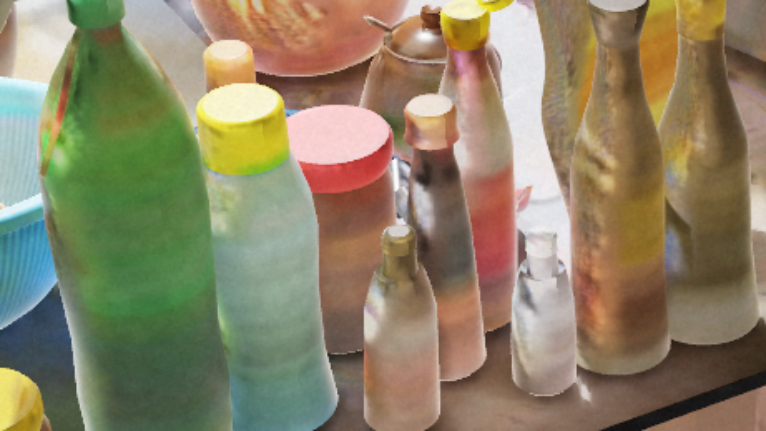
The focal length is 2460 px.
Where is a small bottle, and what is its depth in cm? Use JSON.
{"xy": [392, 308], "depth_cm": 153.8}
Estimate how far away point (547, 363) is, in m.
1.597
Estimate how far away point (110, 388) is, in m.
1.495
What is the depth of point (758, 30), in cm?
193.1
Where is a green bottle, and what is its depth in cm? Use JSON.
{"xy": [145, 168], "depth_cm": 142.4}
